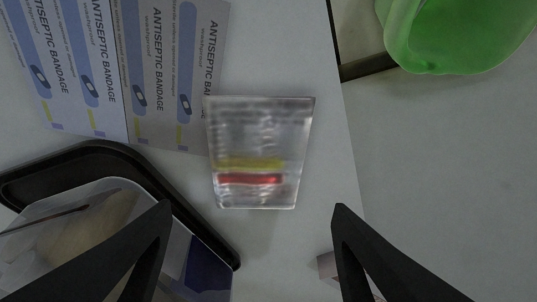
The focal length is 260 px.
(1) From the fingertips, how far forward (along the gripper axis) is the dark blue block seen at (199, 260)? Tell me briefly.
Solution: Estimated 4.4 centimeters.
(2) What's the horizontal offset of the clear flat packet seen at (259, 138) from the tool tip in this view? Tell me briefly.
Solution: Around 0.3 centimeters right.
(3) Alignment to the dark blue block seen at (199, 260), two components please: lateral and vertical. Tell me briefly.
Solution: Adjust 4.3 centimeters left and 9.9 centimeters down.
(4) Before grasping, in my camera's picture, do I need to go up or down to point straight at the clear flat packet seen at (259, 138)? Tell me briefly.
Solution: I'd say up.
(5) Robot, is the surface at (79, 29) under 22 centimeters from your finger tips?
Solution: yes
